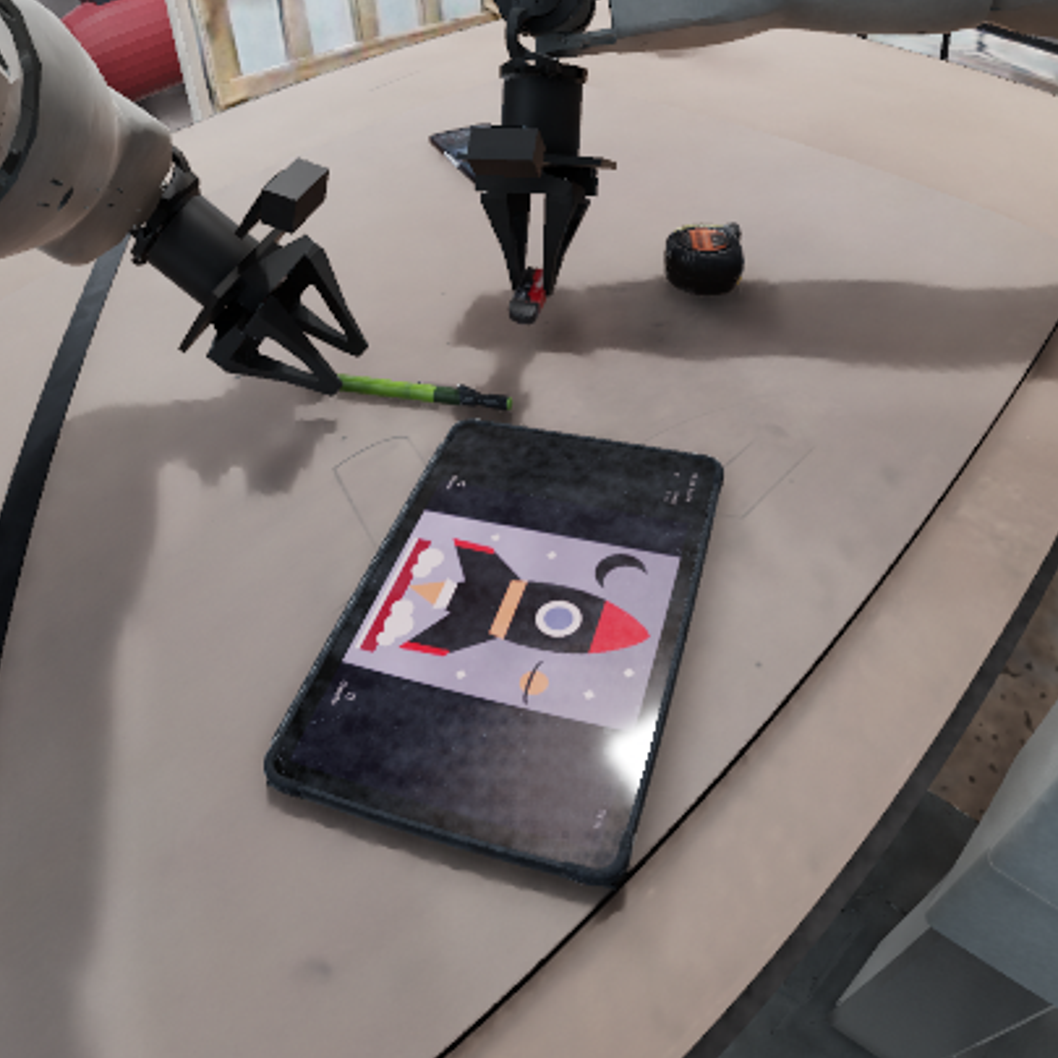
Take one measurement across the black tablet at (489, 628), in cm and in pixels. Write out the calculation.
Actual span ≈ 16.7 cm
Endpoints: (353, 593), (676, 677)
Apparent span = √((676 − 353)² + (677 − 593)²) = 334 px
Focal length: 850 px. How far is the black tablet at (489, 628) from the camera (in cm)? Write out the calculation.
Depth = focal length × actual span / apparent span = 850 × 16.7 / 334 = 42.5 cm
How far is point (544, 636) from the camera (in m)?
0.400
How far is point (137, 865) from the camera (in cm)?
33.0
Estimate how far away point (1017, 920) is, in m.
0.389
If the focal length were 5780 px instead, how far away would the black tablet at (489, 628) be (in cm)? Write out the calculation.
Depth = focal length × actual span / apparent span = 5780 × 16.7 / 334 = 289.0 cm
